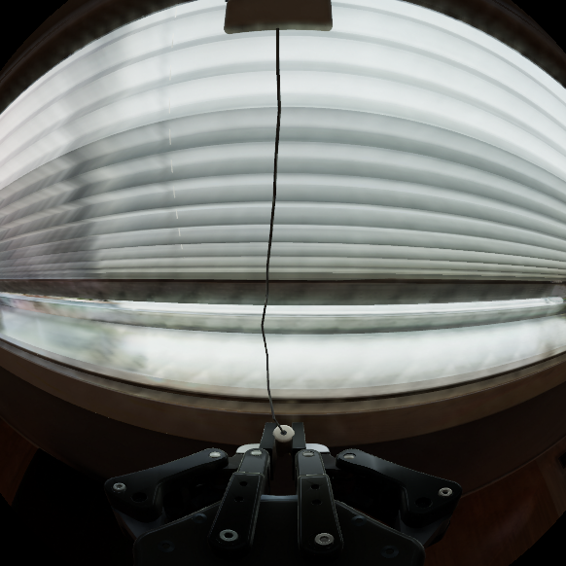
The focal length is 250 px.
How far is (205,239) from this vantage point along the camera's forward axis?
15.9cm

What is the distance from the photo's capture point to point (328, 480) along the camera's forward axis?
0.225 ft

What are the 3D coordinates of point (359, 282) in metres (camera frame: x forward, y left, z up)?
(0.162, -0.052, 0.000)

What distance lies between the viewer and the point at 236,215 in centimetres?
15.5

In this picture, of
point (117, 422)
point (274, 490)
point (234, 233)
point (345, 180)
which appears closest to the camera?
point (345, 180)

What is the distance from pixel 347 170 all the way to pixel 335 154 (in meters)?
0.014

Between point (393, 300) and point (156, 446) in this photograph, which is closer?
point (393, 300)

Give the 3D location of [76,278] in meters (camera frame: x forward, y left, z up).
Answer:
(0.174, 0.193, 0.004)

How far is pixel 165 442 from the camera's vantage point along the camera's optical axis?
230mm

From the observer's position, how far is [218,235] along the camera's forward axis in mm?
161

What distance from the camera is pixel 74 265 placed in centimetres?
17.3

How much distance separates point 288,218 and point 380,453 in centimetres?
27.3

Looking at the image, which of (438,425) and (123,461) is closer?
(438,425)

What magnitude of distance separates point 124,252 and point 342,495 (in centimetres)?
21.5

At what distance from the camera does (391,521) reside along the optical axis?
2.30 inches

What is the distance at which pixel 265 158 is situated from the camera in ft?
0.473

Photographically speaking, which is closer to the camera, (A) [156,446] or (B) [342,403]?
(B) [342,403]

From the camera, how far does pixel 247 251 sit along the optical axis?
16.3 cm

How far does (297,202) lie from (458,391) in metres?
0.188

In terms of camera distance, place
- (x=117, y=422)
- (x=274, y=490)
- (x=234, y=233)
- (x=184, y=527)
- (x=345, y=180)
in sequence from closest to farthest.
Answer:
(x=184, y=527)
(x=345, y=180)
(x=234, y=233)
(x=117, y=422)
(x=274, y=490)

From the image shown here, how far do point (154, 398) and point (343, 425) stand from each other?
0.466 feet

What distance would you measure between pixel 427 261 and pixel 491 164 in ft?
0.321

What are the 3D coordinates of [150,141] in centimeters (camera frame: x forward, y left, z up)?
(13.6, 9.4, 9.9)
